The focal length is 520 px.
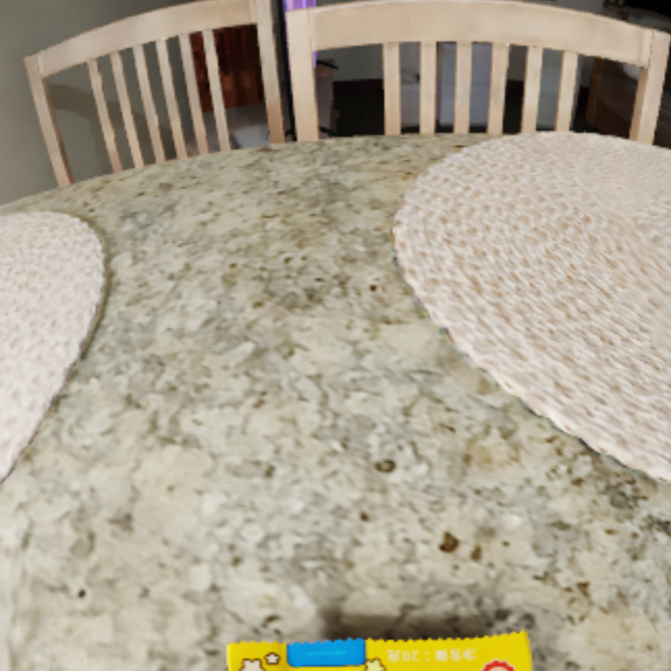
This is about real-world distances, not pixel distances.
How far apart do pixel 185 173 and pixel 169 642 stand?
361mm

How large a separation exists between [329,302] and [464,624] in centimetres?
16.8

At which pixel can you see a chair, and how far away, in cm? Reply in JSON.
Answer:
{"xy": [420, 23], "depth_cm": 56.0}

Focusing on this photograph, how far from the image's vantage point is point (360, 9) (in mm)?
541

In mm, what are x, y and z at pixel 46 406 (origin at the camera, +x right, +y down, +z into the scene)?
(-143, 29, 232)

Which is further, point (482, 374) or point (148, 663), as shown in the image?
point (482, 374)

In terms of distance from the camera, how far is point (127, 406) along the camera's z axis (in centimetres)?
23.0

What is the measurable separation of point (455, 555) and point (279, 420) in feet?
0.297

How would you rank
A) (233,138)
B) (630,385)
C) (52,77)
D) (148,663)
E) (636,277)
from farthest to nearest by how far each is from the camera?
(233,138)
(52,77)
(636,277)
(630,385)
(148,663)

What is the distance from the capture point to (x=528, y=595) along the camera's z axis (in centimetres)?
14.7

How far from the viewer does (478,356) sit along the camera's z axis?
0.222 metres

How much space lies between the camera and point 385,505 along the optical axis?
17.9cm

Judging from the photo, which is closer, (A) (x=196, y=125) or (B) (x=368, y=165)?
(B) (x=368, y=165)

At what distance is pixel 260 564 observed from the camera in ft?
0.549

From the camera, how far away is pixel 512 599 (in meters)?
0.147

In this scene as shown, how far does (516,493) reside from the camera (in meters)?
0.176

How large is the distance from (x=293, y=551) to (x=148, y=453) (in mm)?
79

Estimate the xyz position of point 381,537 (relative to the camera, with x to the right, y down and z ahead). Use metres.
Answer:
(0.015, 0.069, 0.170)
